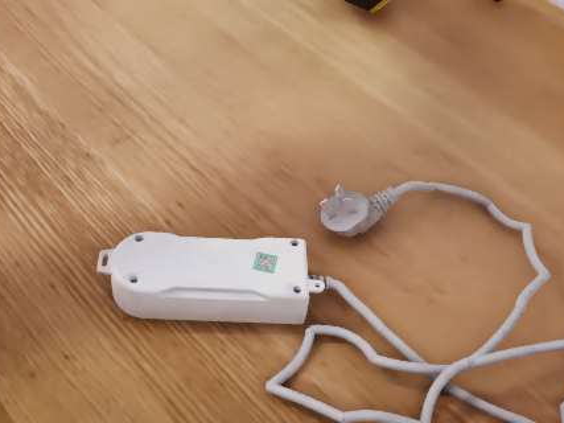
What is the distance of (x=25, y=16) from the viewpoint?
727 mm

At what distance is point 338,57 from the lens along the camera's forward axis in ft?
2.416

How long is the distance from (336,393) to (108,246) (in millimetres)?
191

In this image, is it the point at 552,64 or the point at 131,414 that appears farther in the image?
the point at 552,64

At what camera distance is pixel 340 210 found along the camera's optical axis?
56.6 centimetres

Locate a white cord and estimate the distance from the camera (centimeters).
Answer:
[349, 218], 55.9 centimeters

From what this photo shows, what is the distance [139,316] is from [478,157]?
0.324 m

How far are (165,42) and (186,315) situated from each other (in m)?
0.318

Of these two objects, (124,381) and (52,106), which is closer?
(124,381)

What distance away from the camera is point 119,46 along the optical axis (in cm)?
71.0

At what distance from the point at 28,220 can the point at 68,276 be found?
0.203ft

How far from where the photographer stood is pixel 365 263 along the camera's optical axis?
56.3 centimetres

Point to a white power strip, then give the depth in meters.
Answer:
(271, 267), 0.508 meters

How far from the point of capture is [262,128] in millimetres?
653

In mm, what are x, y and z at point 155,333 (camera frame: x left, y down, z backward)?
(83, 80, -502)

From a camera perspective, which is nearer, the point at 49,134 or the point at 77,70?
the point at 49,134

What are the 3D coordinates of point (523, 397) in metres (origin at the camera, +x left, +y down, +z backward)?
(-0.157, 0.120, -0.500)

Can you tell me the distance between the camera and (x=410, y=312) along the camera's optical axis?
1.761 feet

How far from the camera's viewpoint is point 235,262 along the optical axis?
1.666ft
